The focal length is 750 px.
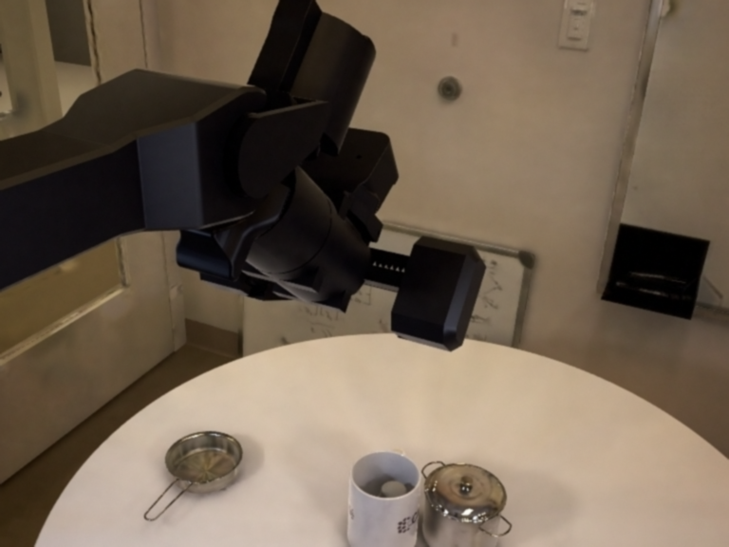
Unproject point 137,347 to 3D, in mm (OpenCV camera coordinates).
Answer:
(-720, 233, 2377)

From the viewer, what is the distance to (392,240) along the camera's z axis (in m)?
2.089

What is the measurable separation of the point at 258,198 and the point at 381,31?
5.407 ft

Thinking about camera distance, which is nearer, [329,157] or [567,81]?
[329,157]

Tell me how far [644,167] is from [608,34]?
31.0cm

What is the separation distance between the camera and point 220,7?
6.702 feet

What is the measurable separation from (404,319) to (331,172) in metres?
0.100

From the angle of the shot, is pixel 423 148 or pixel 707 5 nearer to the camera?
pixel 707 5

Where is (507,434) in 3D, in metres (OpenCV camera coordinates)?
(0.205, 0.230, 1.076)

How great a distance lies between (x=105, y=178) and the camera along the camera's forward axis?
26.4 centimetres

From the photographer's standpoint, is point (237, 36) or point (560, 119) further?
point (237, 36)

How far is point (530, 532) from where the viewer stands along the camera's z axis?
2.988 feet

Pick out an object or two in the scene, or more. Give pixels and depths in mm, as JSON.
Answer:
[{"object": "small silver frying pan", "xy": [197, 473], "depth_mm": 982}, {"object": "silver pot", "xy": [465, 534], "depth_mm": 842}]

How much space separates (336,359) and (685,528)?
1.859ft

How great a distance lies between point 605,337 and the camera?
1949 millimetres

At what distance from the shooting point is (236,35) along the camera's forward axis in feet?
6.748

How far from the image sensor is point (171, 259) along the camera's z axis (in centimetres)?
244.4

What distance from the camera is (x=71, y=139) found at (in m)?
0.270
